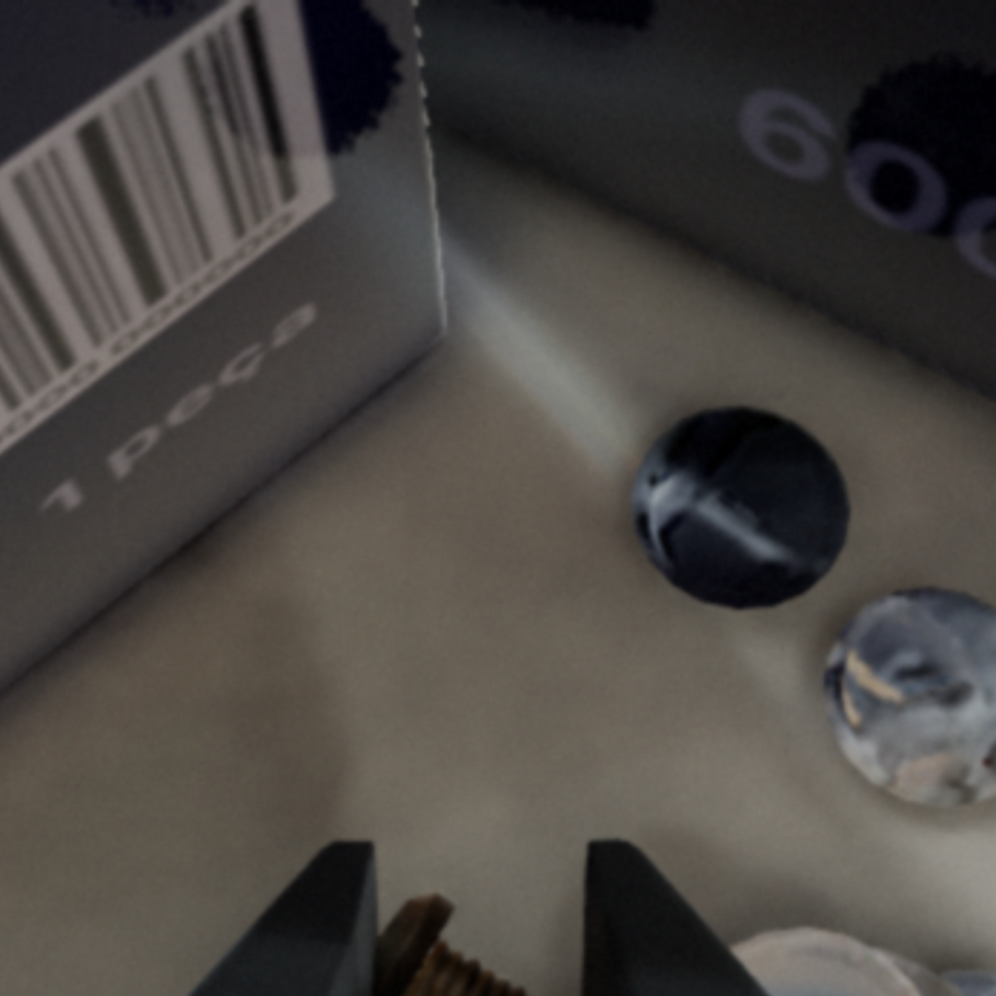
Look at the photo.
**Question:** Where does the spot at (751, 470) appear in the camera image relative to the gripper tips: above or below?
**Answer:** above

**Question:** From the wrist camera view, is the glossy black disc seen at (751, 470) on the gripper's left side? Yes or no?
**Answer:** no

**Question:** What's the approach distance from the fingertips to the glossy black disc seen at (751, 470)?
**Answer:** 6.5 cm

